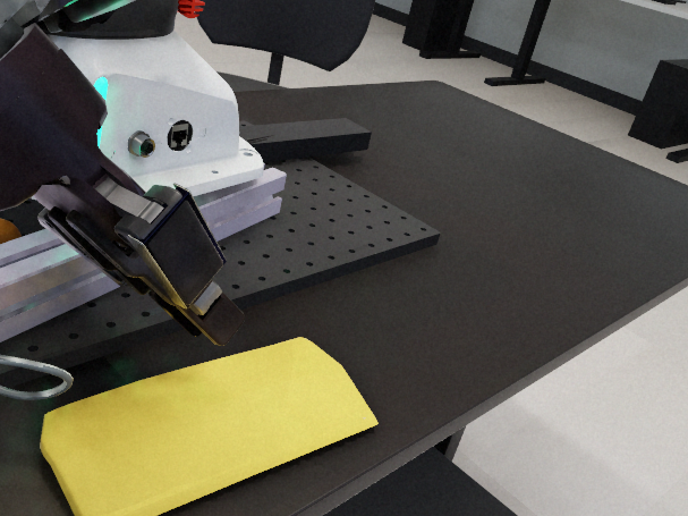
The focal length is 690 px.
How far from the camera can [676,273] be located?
73.6 centimetres

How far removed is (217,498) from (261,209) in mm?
296

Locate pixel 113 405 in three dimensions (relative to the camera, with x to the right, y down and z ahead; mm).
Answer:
(-126, 81, 374)

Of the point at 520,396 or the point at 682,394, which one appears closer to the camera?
the point at 520,396

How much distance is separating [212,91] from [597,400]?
5.070 ft

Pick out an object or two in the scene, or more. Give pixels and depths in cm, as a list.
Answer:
- yellow folded cloth (121, 430): 35.5 cm

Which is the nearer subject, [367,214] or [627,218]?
[367,214]

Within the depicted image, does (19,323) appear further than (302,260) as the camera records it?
No

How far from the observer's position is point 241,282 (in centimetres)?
51.5

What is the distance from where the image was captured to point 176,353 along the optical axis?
44.6 centimetres

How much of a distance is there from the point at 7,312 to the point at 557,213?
61.5 cm

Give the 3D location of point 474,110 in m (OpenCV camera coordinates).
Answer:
(0.214, -0.242, 1.154)

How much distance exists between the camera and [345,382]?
17.13 inches

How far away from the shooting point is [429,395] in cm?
46.6

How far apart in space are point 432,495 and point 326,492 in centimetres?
85.3

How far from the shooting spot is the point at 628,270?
71.8 cm

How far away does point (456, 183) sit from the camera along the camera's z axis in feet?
2.74

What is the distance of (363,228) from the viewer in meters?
0.64
